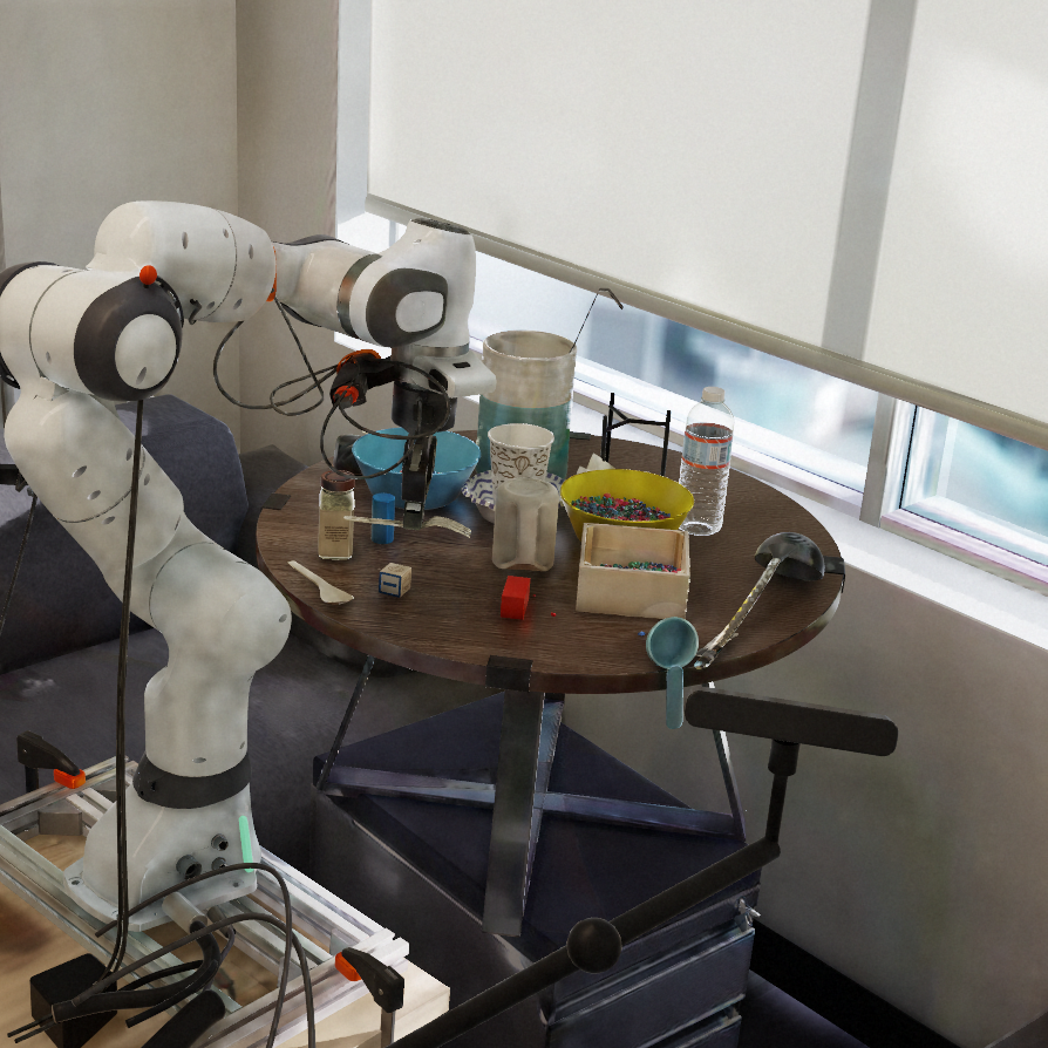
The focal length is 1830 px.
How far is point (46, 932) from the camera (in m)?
2.017
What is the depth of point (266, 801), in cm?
310.2
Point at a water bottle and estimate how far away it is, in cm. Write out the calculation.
Location: (715, 457)
Edges: (697, 535), (712, 402)
Apparent size = sqrt((712 - 697)**2 + (535 - 402)**2) = 134 px
Actual size ~ 18.1 cm
Distance = focal length * actual size / apparent size = 1830 * 18.1 / 134 = 247.2 cm
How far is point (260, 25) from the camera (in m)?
3.650
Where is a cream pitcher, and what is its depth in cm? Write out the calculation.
Location: (535, 537)
Edges: (494, 521), (556, 526)
Apparent size = sqrt((556 - 494)**2 + (526 - 521)**2) = 62 px
Actual size ~ 7.8 cm
Distance = focal length * actual size / apparent size = 1830 * 7.8 / 62 = 230.2 cm
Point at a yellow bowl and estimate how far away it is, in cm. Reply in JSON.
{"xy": [626, 501], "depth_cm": 246.4}
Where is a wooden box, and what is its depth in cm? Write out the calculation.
Location: (617, 572)
Edges: (579, 567), (690, 576)
Apparent size = sqrt((690 - 579)**2 + (576 - 567)**2) = 111 px
Actual size ~ 13.3 cm
Distance = focal length * actual size / apparent size = 1830 * 13.3 / 111 = 219.3 cm
